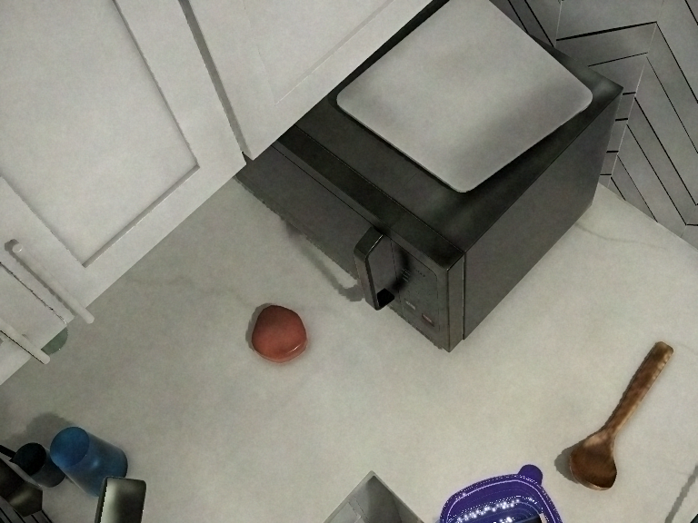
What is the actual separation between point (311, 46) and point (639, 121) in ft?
1.730

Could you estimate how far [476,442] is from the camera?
3.995 feet

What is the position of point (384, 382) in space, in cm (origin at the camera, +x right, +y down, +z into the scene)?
(5.8, 19.6, 128.1)

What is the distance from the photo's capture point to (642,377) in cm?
122.1

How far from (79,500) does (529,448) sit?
0.707m

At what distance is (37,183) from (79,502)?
2.103 feet

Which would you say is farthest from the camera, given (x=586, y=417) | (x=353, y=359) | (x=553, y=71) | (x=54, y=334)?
(x=353, y=359)

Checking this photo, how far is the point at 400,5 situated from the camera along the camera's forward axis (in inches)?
43.27

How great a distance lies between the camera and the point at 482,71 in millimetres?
1104

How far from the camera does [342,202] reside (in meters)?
1.114

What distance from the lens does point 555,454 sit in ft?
3.920

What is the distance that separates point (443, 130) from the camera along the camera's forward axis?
1.067m

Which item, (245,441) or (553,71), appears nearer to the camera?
(553,71)

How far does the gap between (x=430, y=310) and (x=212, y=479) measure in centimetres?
43.5

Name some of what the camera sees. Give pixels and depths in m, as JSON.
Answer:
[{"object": "blue cup", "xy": [73, 444], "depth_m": 1.160}, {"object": "tray", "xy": [500, 91], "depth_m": 1.084}, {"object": "small red tub", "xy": [274, 324], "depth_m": 1.318}, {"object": "dark wooden ladle", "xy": [601, 477], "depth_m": 1.157}, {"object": "purple lunch box lid", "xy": [477, 493], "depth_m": 1.181}]

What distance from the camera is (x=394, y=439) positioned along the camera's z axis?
48.67 inches

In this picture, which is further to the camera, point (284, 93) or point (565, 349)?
point (565, 349)

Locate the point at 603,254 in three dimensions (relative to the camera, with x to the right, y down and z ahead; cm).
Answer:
(43.0, -1.2, 133.8)
